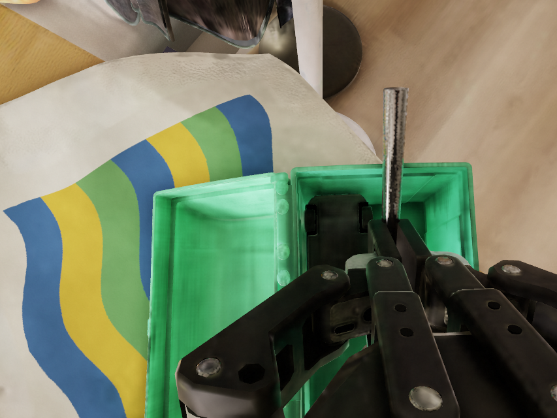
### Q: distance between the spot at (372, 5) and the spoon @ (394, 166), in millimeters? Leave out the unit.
1309

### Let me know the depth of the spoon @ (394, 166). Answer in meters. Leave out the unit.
0.149

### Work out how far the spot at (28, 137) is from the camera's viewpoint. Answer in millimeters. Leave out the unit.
239

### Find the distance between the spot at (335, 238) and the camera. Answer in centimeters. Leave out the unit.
18.7

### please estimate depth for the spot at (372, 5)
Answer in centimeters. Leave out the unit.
125.7

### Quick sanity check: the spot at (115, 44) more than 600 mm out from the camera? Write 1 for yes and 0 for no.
1

